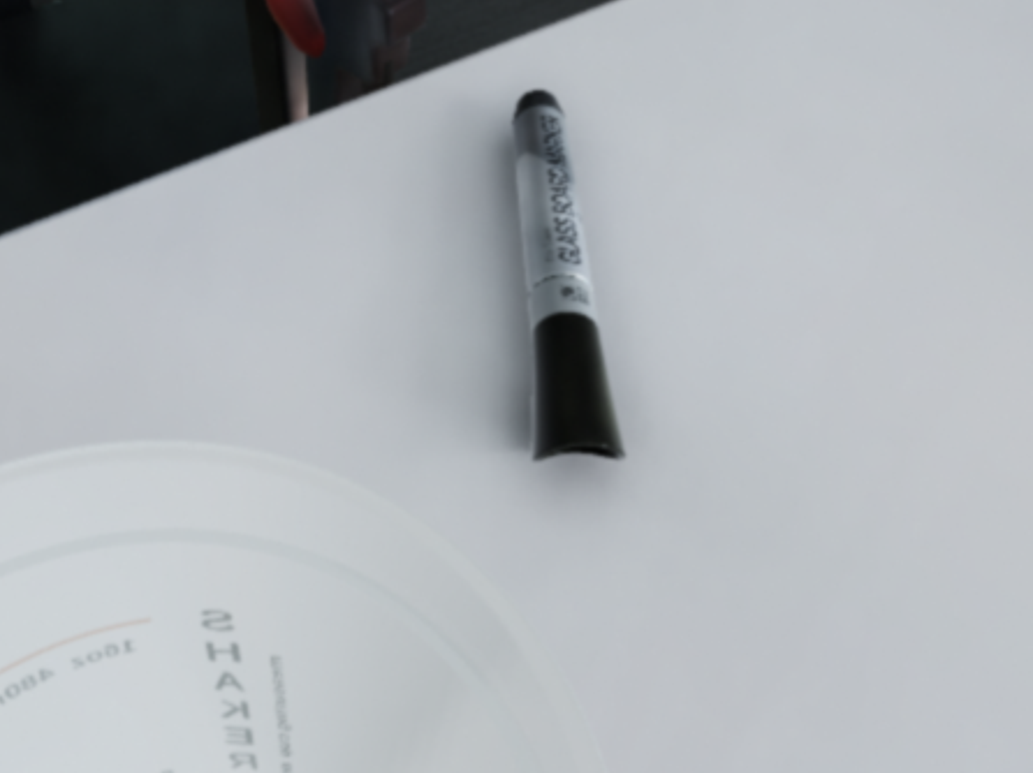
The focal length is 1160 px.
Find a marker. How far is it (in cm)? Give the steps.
Position in the image: (543, 153)
Edge pixels: (521, 215), (578, 209)
Apparent size = √((578 - 521)² + (215 - 209)²) = 57 px
Real size ≈ 1.5 cm
Depth = focal length × real size / apparent size = 1160 × 1.5 / 57 = 30.5 cm
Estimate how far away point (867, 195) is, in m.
0.330
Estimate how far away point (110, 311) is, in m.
0.300
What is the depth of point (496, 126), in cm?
35.5
